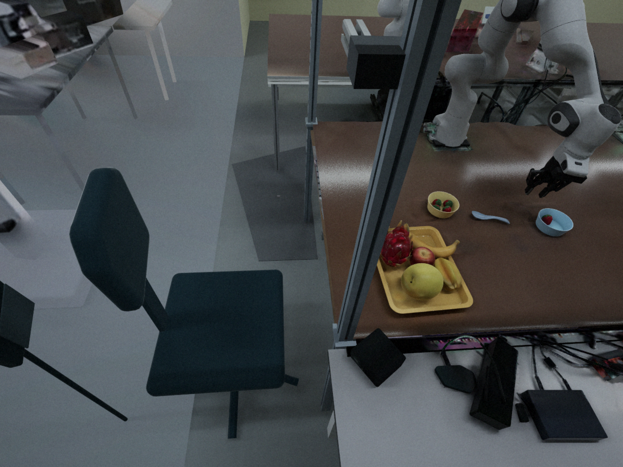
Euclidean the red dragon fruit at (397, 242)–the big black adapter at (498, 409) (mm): 504
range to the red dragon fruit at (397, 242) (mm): 1059
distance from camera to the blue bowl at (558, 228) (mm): 1268
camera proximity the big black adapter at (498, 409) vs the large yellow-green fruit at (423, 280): big black adapter
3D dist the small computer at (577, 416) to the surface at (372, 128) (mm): 1374
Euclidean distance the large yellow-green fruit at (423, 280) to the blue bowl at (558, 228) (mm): 716
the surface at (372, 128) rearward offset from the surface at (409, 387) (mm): 831
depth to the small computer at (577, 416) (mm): 813
